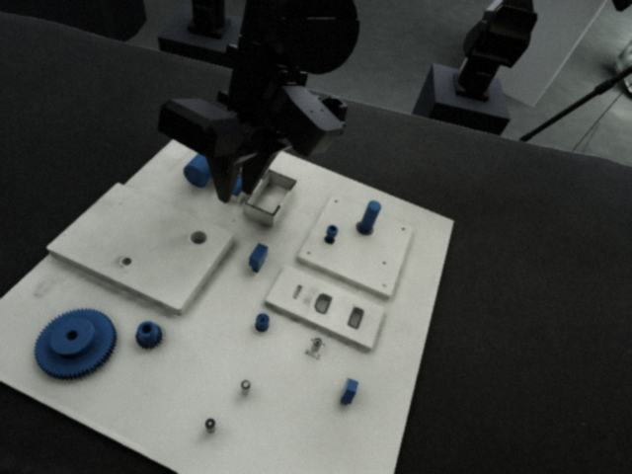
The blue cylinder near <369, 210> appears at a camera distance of 453 mm.
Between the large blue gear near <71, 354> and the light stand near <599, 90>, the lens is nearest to the large blue gear.
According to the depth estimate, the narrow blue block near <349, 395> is 350 mm from the camera.
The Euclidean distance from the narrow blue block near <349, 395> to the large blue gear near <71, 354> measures 235 mm.
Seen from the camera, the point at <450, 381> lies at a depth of 402 mm.
